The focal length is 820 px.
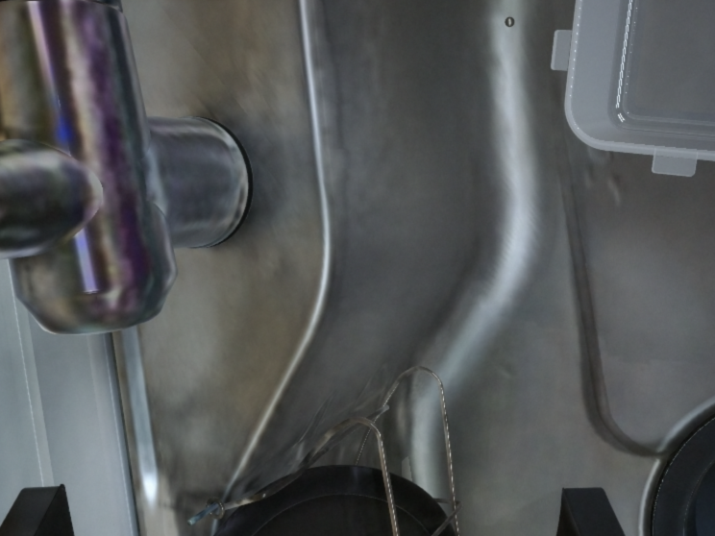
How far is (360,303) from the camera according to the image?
1.156 ft

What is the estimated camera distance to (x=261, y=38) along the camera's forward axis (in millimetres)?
313

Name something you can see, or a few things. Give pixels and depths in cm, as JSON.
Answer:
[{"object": "small wire rack", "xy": [318, 446], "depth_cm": 37.1}]

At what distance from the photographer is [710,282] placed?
16.73 inches

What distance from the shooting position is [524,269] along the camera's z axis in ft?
1.52

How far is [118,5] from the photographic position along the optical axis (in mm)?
263

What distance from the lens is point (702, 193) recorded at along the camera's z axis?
1.374 feet

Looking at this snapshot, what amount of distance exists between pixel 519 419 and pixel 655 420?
0.249 feet

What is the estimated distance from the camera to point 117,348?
0.35 meters

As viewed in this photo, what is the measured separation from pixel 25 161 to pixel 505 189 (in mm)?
283

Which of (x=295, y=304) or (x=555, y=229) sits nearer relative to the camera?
(x=295, y=304)

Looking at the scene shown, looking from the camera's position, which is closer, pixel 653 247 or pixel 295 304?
pixel 295 304

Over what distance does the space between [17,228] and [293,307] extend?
124 mm

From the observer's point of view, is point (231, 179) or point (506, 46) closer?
point (231, 179)

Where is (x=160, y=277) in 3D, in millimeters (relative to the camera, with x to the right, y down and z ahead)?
(-63, 3, 261)

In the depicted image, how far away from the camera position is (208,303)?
1.117 feet

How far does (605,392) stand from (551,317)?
0.05 meters

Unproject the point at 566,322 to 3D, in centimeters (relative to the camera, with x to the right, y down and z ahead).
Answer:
(11.8, 3.1, 46.0)
